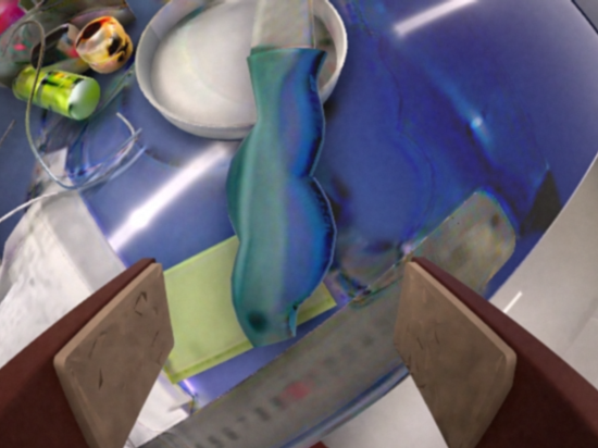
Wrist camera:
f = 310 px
The side-to-side move that centers the gripper on the green cylinder at [59, 99] is 11.3cm to the left.
From the end effector fingertips to the knife at [286, 201] it is 4.3cm.
To line the gripper up with the surface at [274, 401], it should move 0.3cm to the left and 7.3cm down.
The gap from the gripper tips to the surface at [189, 36] is around 15.5cm.
The axial distance from the jaws to the surface at [339, 353] is 5.0cm.
Horizontally, the surface at [339, 353] is offset from the gripper to the right.
In the eye-in-hand camera, the up/down gap between the gripper's aim and the green cylinder at [59, 99] is 7.4cm up.
On the wrist cam picture, the surface at [339, 353] is away from where the fingers aim, vertically, by 5.0cm down.
